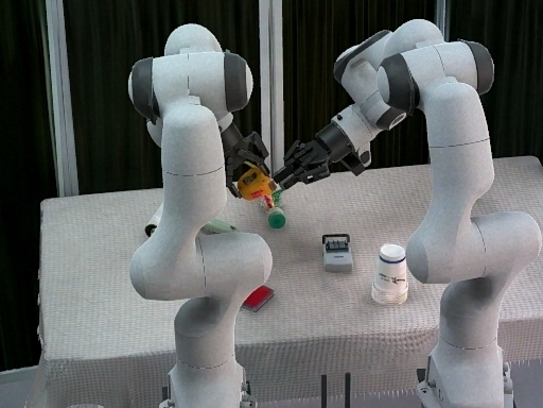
> At what distance from the camera does pixel <453, 70> appear (feet)? Answer in a sentence.
In this image, the depth of pixel <453, 70> is roughly 9.6 ft.
> What's the camera depth reading for the paper cup located at <391, 257> (feet)? Answer in a sentence.
The depth of the paper cup located at <391, 257> is 10.8 ft.
> Need depth of the grey roller stamp located at <339, 256> from the camera. [feet] Answer in a sentence.
The depth of the grey roller stamp located at <339, 256> is 11.3 ft.
> Is the gap between the camera and the colourful tufted cylinder located at <280, 219> smaller than 9.3 ft? Answer yes or no.
No
> Need the closer of pixel <197, 124> and the orange tape measure located at <256, 188> to the camera. Answer in a sentence.
Looking at pixel <197, 124> and the orange tape measure located at <256, 188>, the camera sits closer to pixel <197, 124>.
